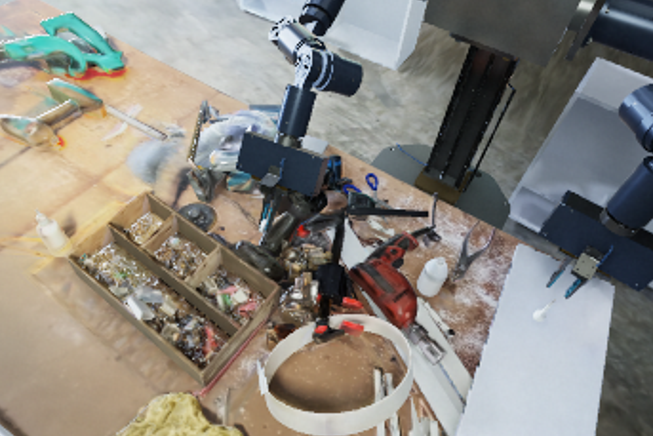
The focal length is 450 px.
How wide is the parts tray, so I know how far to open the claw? about 8.7 in
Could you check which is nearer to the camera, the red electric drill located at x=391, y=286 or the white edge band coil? the white edge band coil
